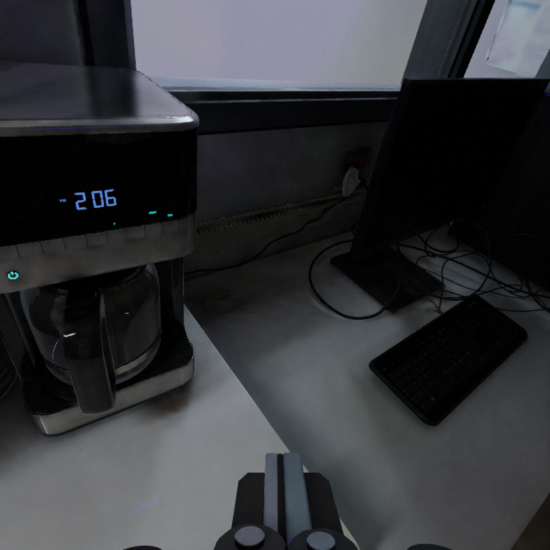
distance the black keyboard at column 434, row 352 to the computer monitor at column 425, row 139 ... 44.1cm
depth difference (the black keyboard at column 434, row 352 farther than pixel column 123, row 452) ... 35.9cm
range to the computer monitor at column 425, row 139 ... 66.1cm
pixel column 489, row 341 compared to pixel column 132, row 117, nearer ... Pixel column 132, row 117
pixel column 115, row 370 camera depth ... 42.4cm
lens-to-pixel column 26, row 381 distance ... 42.8cm
straight-line distance pixel column 394, row 441 to pixel column 5, row 198 ... 65.2cm
